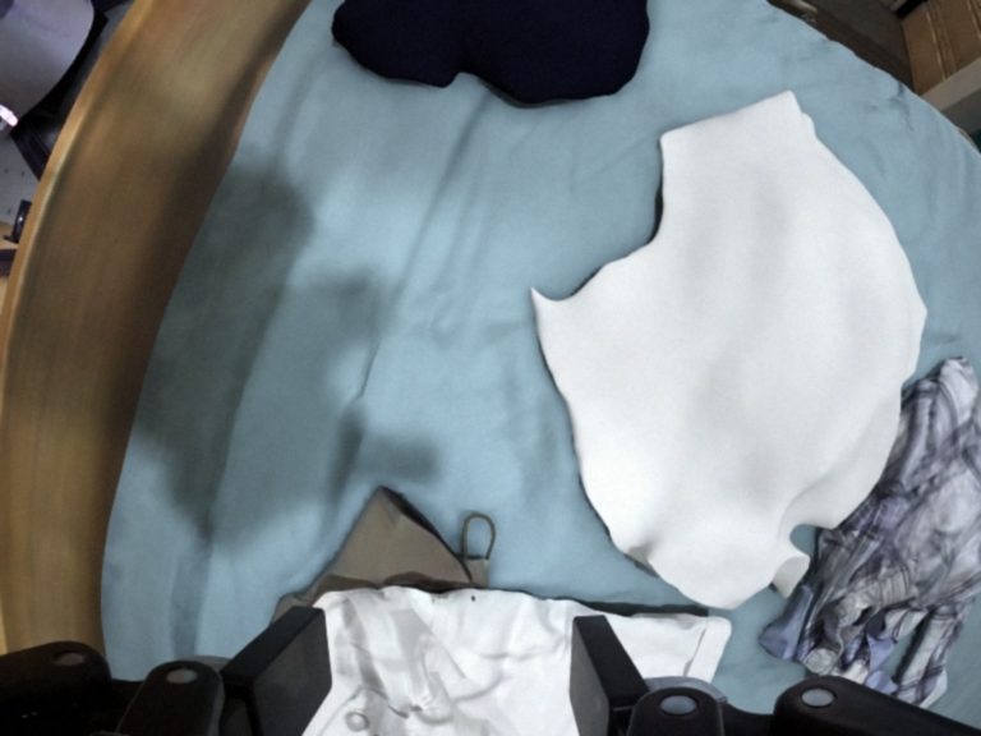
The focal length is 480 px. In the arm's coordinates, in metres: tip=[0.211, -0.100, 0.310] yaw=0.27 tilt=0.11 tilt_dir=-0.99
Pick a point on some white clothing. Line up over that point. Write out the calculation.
White clothing: at (673, 368)
Where the gripper would land: (465, 461)
Gap right in the picture: about 0.143 m
Gap up in the picture: about 0.067 m
Picture right, in the arm's axes = (cos(yaw), sin(yaw)) = (cos(0.27), sin(0.27)) = (0.964, 0.267)
Picture up, in the arm's axes = (-sin(yaw), cos(yaw)) = (-0.267, 0.964)
Move = gap right * picture right + gap up * picture up = 0.143 * (0.964, 0.267) + 0.067 * (-0.267, 0.964) = (0.120, 0.103) m
Target = tip + move = (0.211, -0.100) + (0.120, 0.103) = (0.331, 0.003) m
Distance to move = sqrt(0.120^2 + 0.103^2) = 0.158 m
Lined up to begin with (within 0.02 m)? 0.158 >= 0.02, so no
